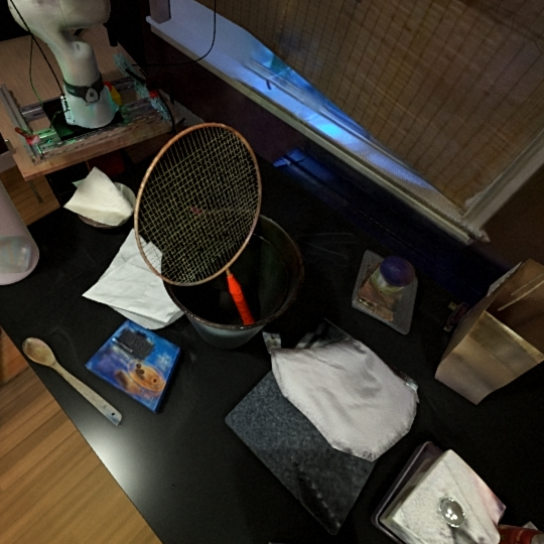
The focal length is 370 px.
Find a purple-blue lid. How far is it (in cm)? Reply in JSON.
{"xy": [399, 271], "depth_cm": 91.5}
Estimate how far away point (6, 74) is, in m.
1.45
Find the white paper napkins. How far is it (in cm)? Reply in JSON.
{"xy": [109, 208], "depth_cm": 107.3}
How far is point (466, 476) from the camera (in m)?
0.73
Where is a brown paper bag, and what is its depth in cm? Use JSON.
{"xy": [495, 328], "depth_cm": 70.9}
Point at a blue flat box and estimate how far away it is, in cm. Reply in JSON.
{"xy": [155, 362], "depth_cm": 85.9}
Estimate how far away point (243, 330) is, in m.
0.71
